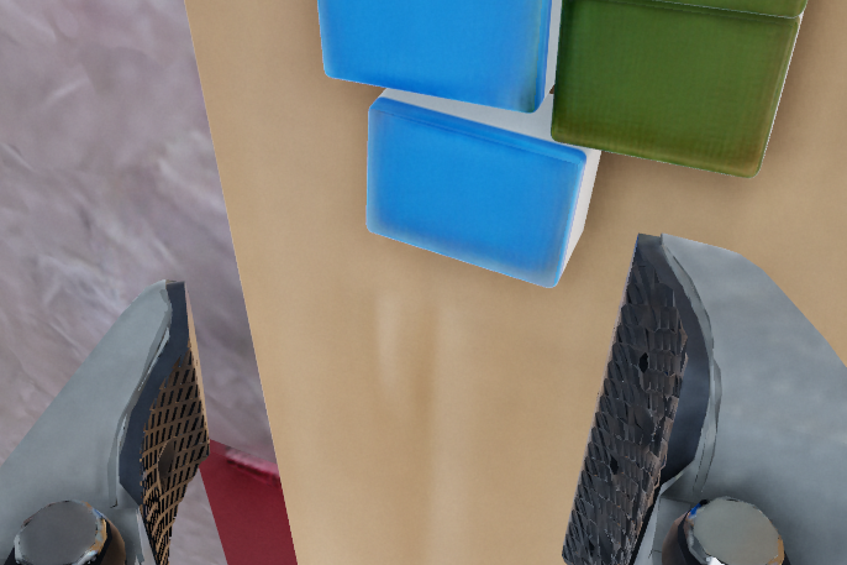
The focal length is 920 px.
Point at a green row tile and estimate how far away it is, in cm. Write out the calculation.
Pixel: (629, 46)
Edges: (555, 72), (781, 95)
Size in the image = √((781 − 555)² + (95 − 72)²) = 227 px
Real size ≈ 3.6 cm
Depth = focal length × real size ÷ size in the image = 920 × 3.6 ÷ 227 = 14.6 cm
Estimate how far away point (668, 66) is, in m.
0.15
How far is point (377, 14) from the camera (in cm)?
16.2
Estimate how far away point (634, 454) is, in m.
0.10
